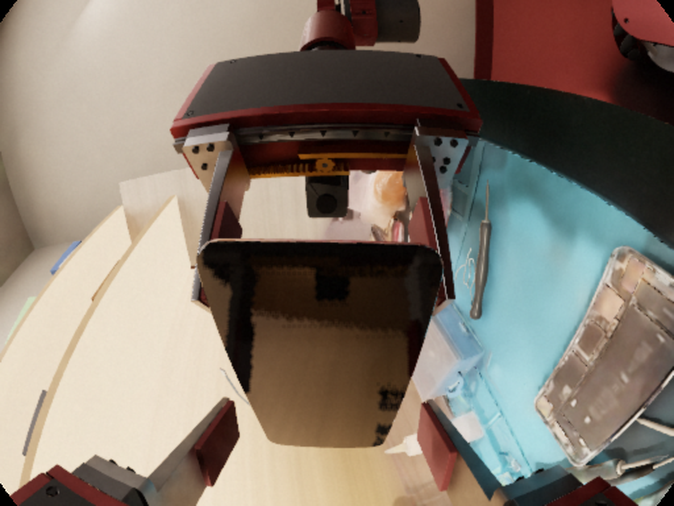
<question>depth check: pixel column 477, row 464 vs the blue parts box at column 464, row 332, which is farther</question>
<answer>Looks like the blue parts box at column 464, row 332.</answer>
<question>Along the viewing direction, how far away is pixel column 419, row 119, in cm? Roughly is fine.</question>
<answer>12cm from the camera.</answer>
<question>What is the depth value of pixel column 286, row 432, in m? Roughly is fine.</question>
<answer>Pixel column 286, row 432 sits about 0.14m away.</answer>
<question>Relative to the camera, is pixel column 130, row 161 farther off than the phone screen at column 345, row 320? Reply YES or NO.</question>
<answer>YES</answer>
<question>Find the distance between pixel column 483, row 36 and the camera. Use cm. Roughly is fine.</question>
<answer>Approximately 88cm.</answer>
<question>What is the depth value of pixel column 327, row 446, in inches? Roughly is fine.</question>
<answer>About 6in from the camera.</answer>
